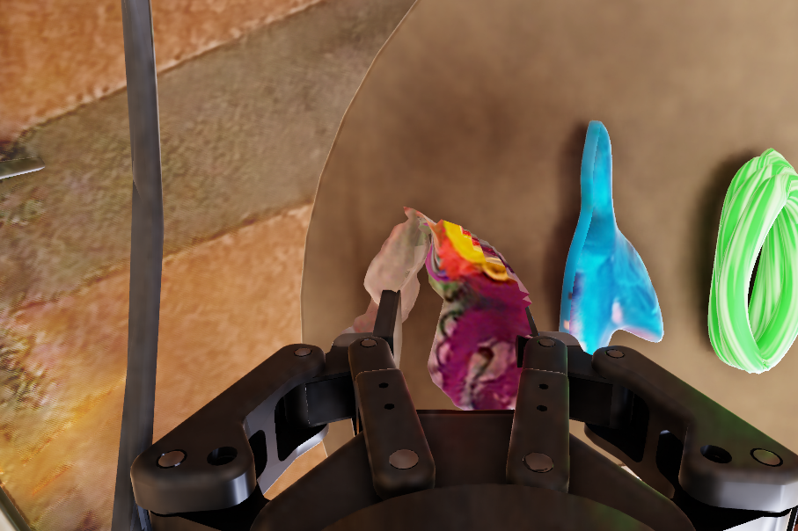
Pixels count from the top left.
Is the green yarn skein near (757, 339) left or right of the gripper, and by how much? Right: 5.3 inches.
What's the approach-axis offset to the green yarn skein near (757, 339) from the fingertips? About 1.1 inches.
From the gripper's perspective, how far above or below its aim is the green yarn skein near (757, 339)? Down: 1.0 inches.
